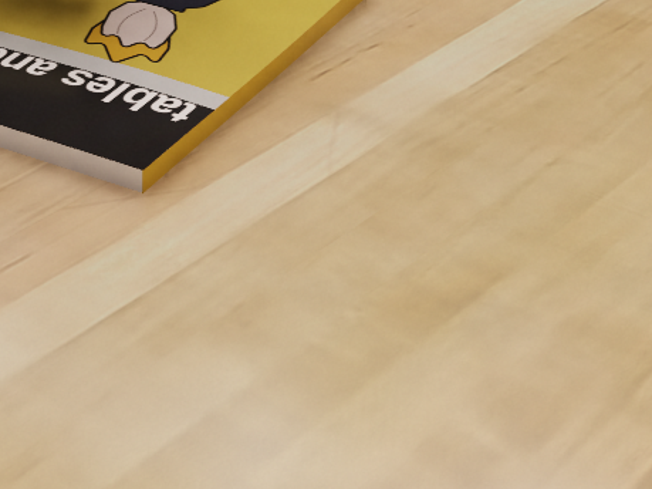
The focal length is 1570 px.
Can you tell how far the surface at column 553, row 455 is from the camera? -> 44 centimetres
For the surface at column 147, row 339 and the surface at column 287, row 94, whose distance to the camera is larger? -> the surface at column 287, row 94
How far apart are the surface at column 316, row 27 and the surface at column 287, row 94 in real space, point to point? -> 5 centimetres
How far is it from the surface at column 147, row 339 over to the surface at column 587, row 61? -> 26 centimetres
How much farther from the camera is the surface at column 316, row 27 than the surface at column 395, row 380? -> 18 centimetres
How far does the surface at column 191, row 49 lie from the point of view of this shot? -> 61 centimetres
Judging from the image, how far is the surface at column 191, row 49 from the surface at column 395, row 380? -> 20 centimetres
